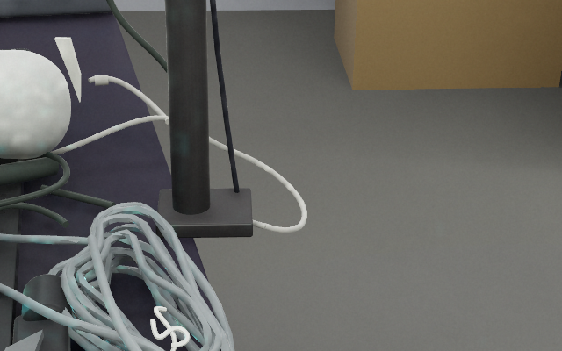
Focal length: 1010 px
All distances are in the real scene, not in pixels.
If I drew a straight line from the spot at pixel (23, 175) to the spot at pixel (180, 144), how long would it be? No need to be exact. 13 cm
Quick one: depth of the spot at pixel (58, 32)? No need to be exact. 111 cm
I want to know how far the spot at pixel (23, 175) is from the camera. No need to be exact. 76 cm
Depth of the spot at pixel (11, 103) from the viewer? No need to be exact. 73 cm
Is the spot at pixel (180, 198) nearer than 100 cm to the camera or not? yes
